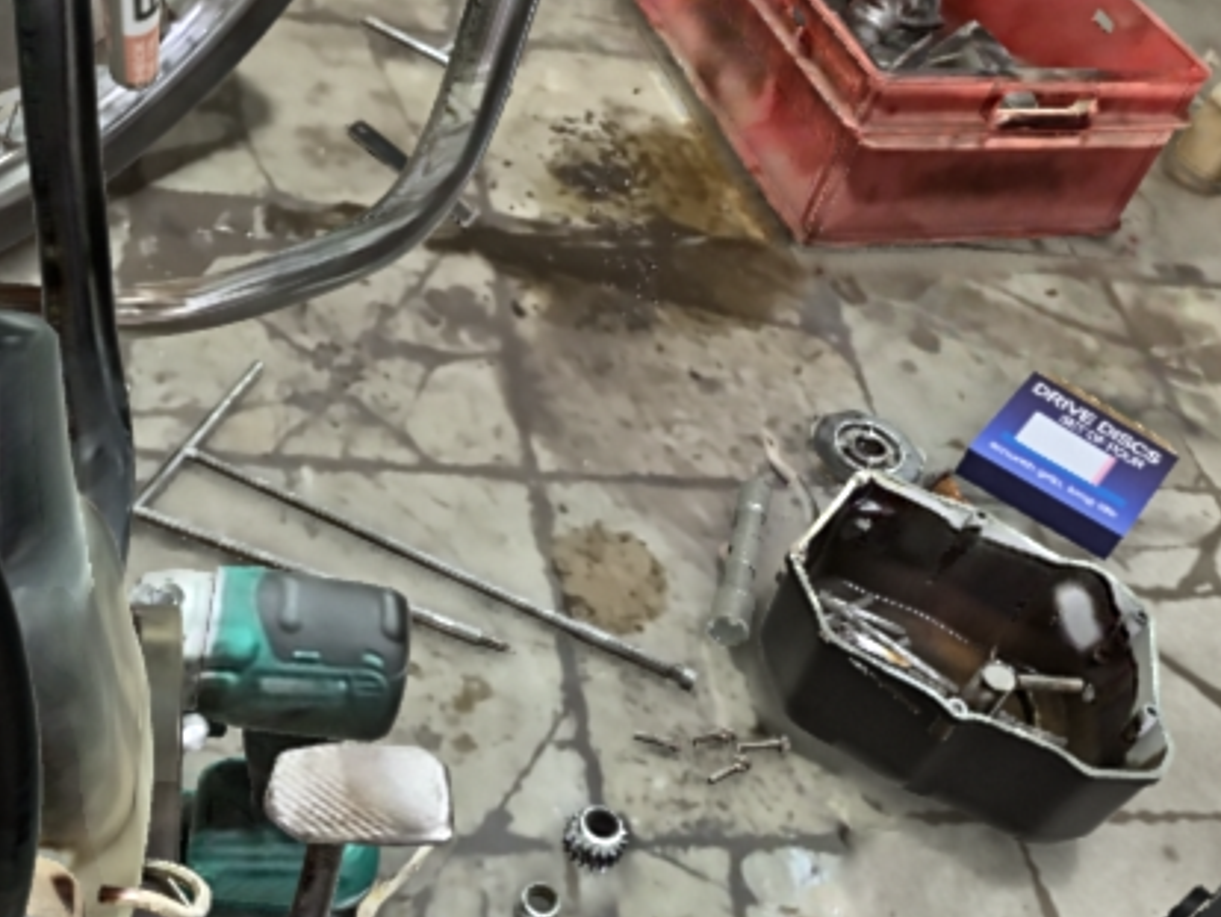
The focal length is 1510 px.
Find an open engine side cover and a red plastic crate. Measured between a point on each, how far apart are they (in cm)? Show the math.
Open engine side cover: at (998, 614), depth ≈ 100.5 cm
Red plastic crate: at (1116, 98), depth ≈ 129.8 cm
Offset across the image ≈ 45.9 cm
Depth offset = 129.8 − 100.5 = 29.3 cm
Total distance = √(offset across the image² + depth offset²) = √(45.9² + 29.3²) = 54.5 cm
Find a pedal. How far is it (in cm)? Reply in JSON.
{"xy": [340, 785], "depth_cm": 50.0}
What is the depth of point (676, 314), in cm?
121.7
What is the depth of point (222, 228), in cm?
117.8
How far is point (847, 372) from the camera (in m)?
1.21
